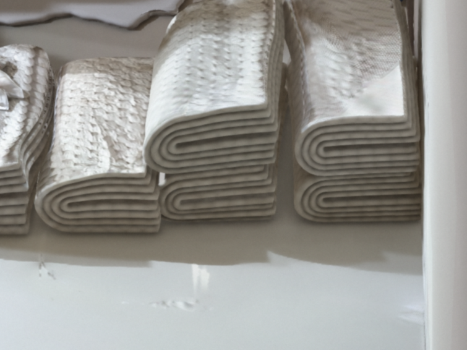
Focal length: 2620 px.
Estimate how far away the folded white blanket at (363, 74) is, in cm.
446.7
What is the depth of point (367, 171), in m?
4.343
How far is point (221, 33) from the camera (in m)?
4.547
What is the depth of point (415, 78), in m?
4.680
